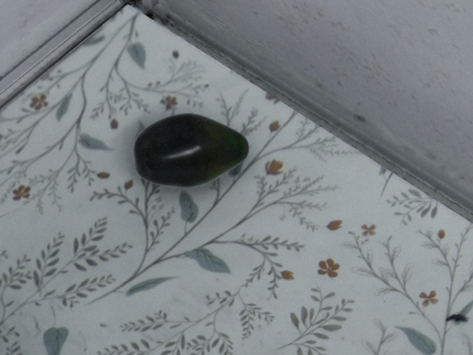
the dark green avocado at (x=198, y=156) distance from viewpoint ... 1033 mm
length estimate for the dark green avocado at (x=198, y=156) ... 91 mm
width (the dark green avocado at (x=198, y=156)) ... 57 mm
